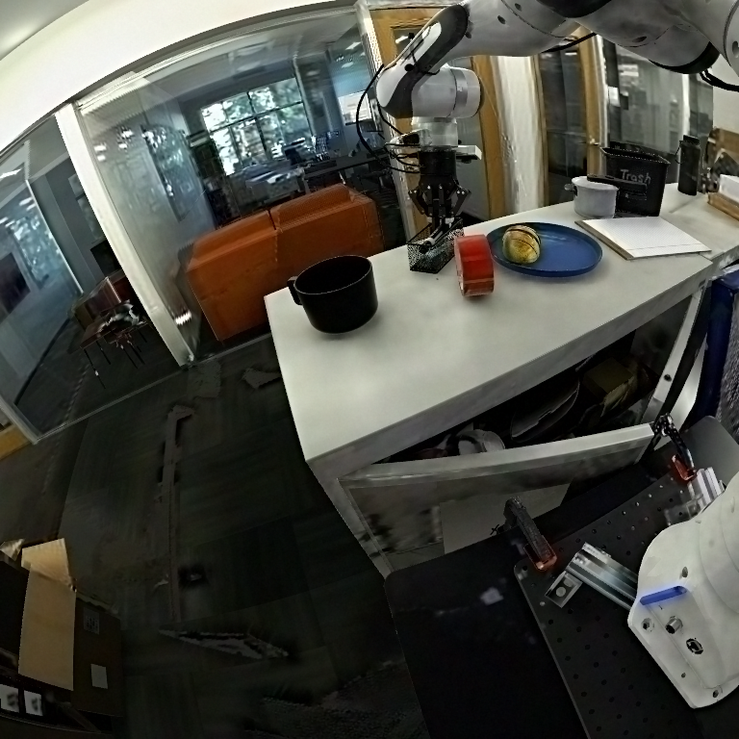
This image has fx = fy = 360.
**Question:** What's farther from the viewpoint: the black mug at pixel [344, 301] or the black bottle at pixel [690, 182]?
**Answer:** black bottle

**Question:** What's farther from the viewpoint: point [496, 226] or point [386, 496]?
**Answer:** point [496, 226]

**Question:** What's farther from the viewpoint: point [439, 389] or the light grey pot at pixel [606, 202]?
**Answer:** light grey pot at pixel [606, 202]

